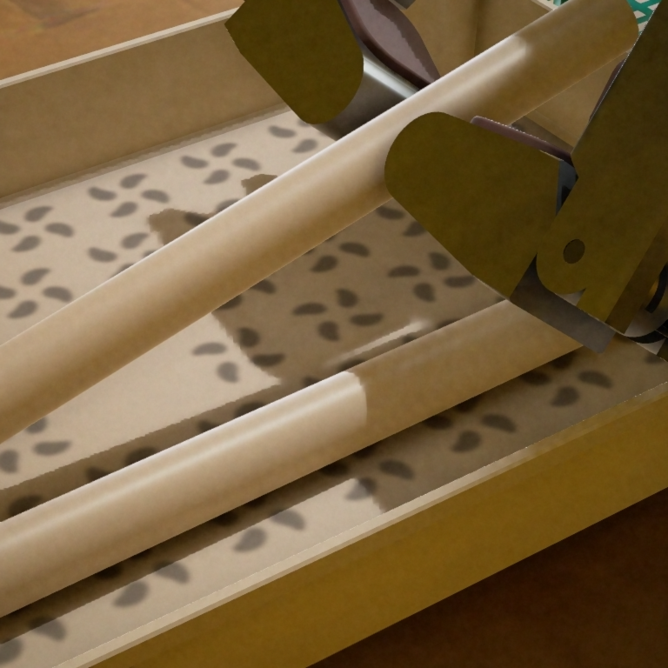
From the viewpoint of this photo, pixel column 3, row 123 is 49.9 cm away.
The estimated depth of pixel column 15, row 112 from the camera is 50.0 cm.
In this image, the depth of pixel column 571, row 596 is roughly 42.2 cm.
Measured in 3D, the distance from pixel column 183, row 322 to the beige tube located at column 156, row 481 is 3.5 cm.
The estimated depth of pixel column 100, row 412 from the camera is 43.9 cm.
